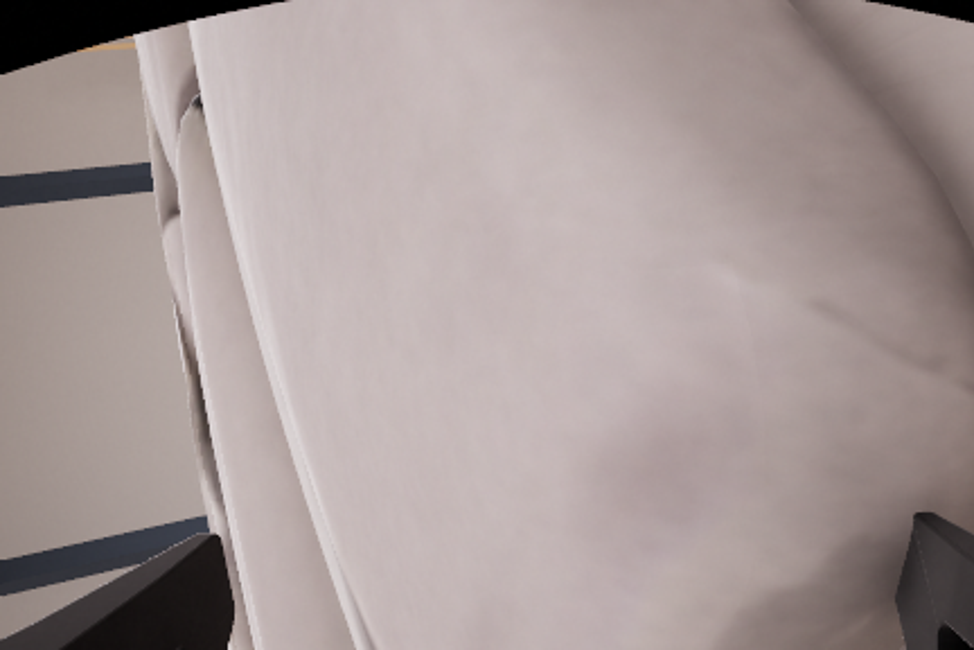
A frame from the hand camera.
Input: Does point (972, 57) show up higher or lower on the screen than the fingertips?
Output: higher
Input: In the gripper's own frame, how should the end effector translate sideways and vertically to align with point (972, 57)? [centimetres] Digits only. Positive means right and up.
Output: 5, 6
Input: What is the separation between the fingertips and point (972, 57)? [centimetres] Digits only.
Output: 8
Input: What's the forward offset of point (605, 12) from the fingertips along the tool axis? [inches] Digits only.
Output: 2
